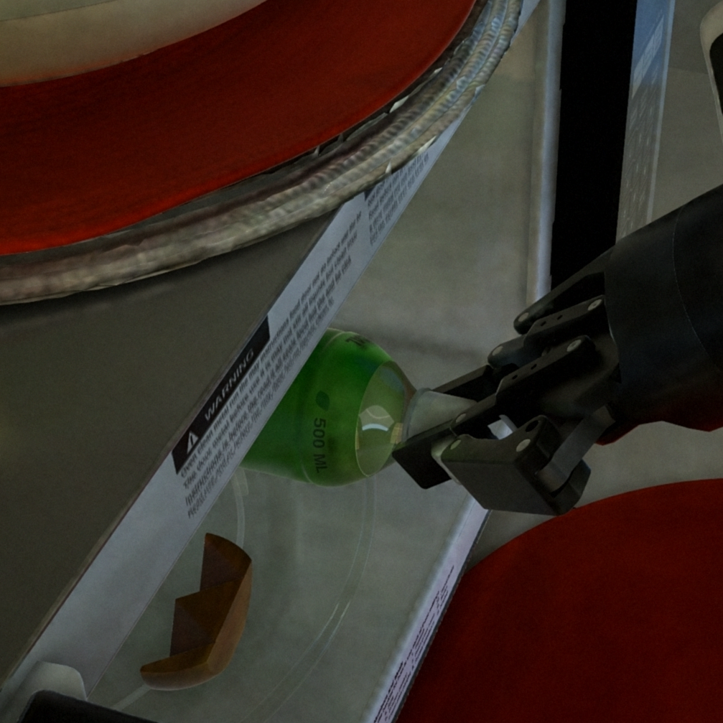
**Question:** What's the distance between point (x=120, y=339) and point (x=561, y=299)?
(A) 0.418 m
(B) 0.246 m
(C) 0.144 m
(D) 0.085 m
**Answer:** B

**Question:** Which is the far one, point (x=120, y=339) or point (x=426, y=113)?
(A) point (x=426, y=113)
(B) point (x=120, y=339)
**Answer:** A

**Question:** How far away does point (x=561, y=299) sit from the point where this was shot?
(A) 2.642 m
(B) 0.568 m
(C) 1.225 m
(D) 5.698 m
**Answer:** B

